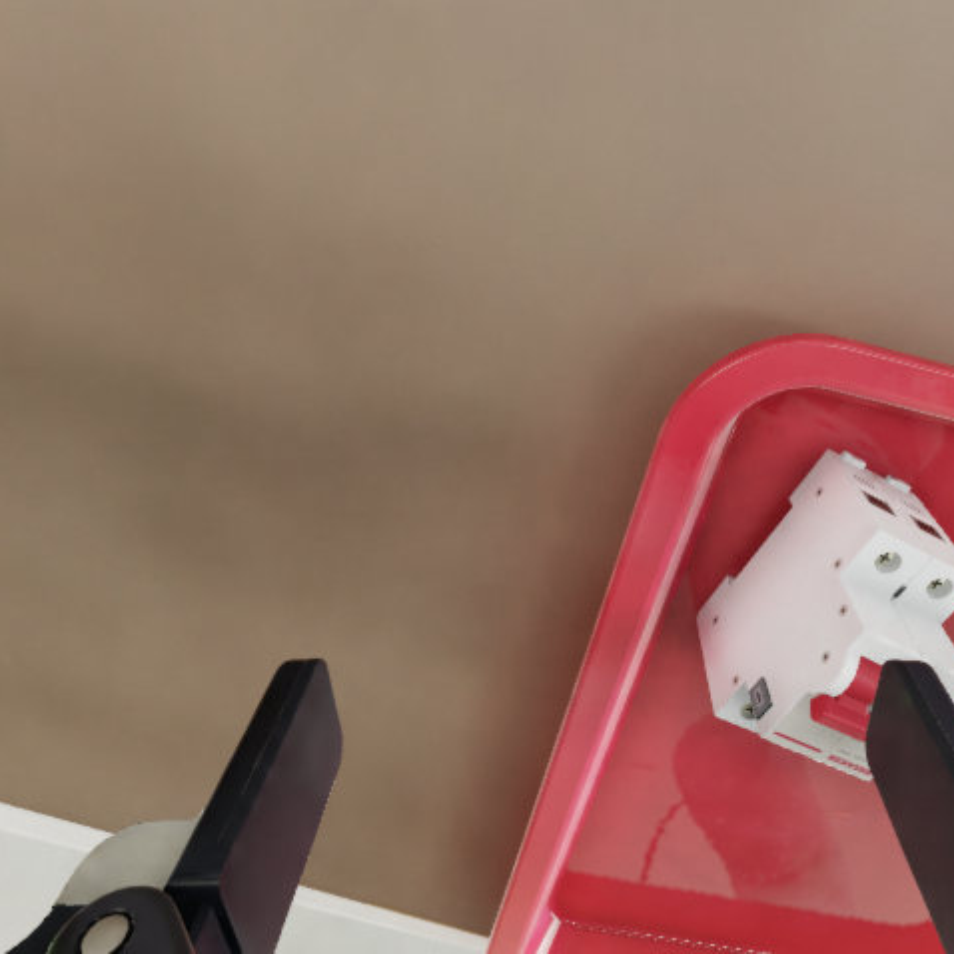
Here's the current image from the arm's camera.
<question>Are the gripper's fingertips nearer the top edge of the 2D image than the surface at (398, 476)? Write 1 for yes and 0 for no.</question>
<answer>0.</answer>
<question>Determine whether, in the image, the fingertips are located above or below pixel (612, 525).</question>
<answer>The fingertips appear below pixel (612, 525) in the image.</answer>
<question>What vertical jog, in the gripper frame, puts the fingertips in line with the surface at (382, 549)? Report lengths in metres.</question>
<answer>It's 0.052 metres down in the gripper's frame.</answer>
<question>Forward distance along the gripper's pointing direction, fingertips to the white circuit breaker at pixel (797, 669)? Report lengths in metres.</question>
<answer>0.045 metres ahead.</answer>
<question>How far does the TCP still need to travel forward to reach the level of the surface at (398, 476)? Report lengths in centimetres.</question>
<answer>It's 10.8 centimetres.</answer>
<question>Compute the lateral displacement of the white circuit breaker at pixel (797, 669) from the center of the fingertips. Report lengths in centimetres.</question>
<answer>It comes to 5.5 centimetres to the right.</answer>
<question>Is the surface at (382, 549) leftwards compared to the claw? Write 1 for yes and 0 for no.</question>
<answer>1</answer>
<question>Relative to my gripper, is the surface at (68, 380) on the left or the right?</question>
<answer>Should be left.</answer>
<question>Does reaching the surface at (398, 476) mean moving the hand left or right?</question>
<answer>Confirmed: left.</answer>
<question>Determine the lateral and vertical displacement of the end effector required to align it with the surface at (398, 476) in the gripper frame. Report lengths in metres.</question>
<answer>The gripper should go 0.062 metres to the left and 0.023 metres down.</answer>
